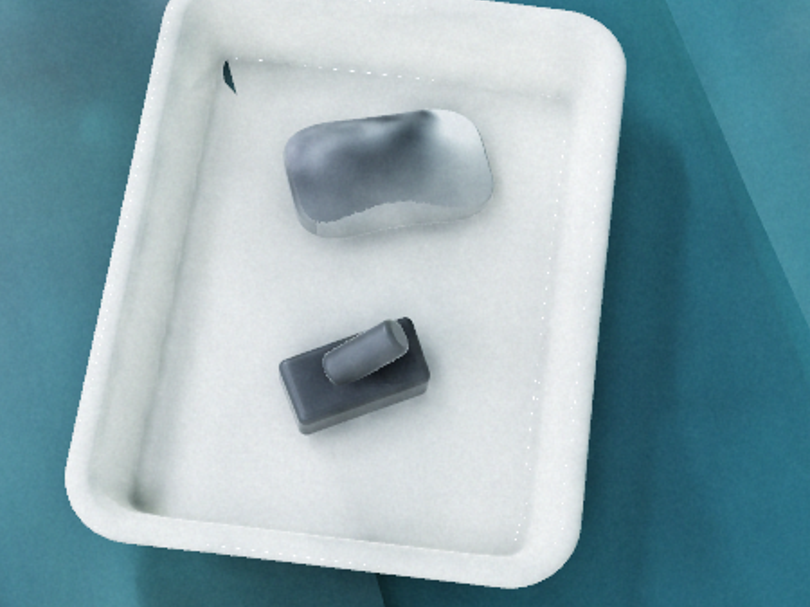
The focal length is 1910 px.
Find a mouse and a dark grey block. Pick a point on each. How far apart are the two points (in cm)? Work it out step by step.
Mouse: at (342, 181), depth ≈ 89.7 cm
Dark grey block: at (377, 366), depth ≈ 86.3 cm
Gap in the image plane ≈ 8.8 cm
Depth gap = 89.7 - 86.3 = 3.4 cm
Straight-line distance = √(gap in the image plane² + depth gap²) = √(8.8² + 3.4²) = 9.4 cm
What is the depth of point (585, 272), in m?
0.874
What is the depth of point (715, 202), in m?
0.946
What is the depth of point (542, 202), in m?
0.936
